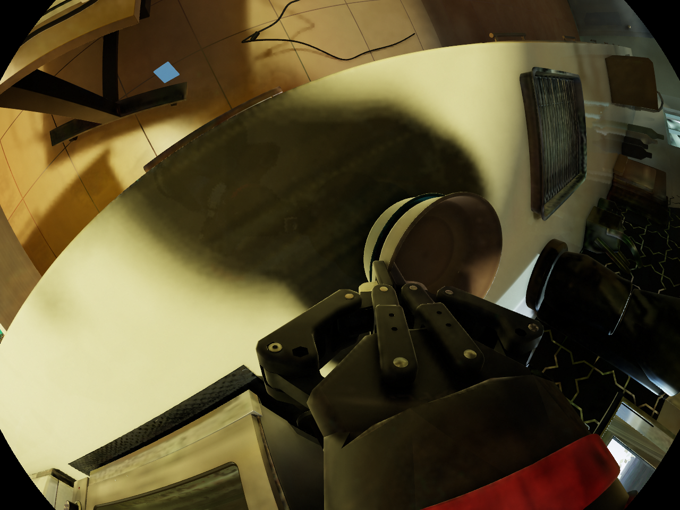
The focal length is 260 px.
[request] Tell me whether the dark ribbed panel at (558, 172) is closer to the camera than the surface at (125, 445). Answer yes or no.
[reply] no
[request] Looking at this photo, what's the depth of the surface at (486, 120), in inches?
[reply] 10.1 inches
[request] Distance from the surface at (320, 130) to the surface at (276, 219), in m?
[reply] 0.078 meters
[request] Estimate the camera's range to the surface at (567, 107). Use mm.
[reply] 319 millimeters
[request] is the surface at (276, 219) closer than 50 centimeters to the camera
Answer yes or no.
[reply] yes
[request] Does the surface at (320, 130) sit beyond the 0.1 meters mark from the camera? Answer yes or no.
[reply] yes
